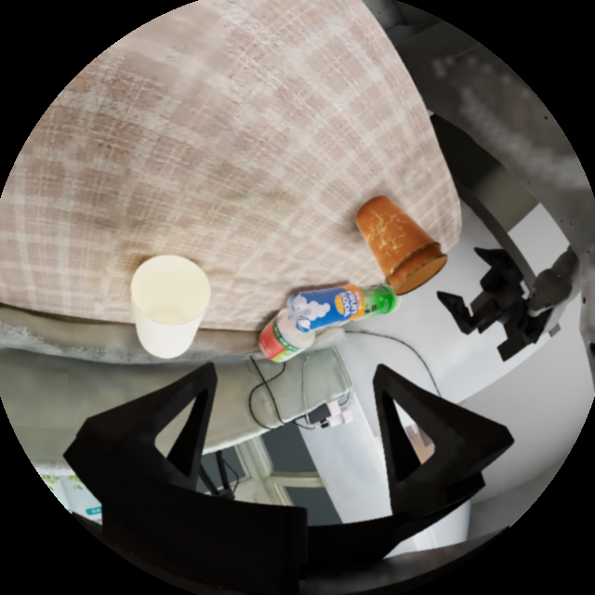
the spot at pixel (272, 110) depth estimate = 10.3 cm
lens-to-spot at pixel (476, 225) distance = 46.2 cm
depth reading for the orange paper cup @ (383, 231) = 20.0 cm
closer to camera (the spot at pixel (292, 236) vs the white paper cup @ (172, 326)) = the white paper cup @ (172, 326)
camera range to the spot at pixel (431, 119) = 56.7 cm
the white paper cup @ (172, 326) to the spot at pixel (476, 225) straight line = 74.3 cm
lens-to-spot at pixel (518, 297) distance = 18.8 cm
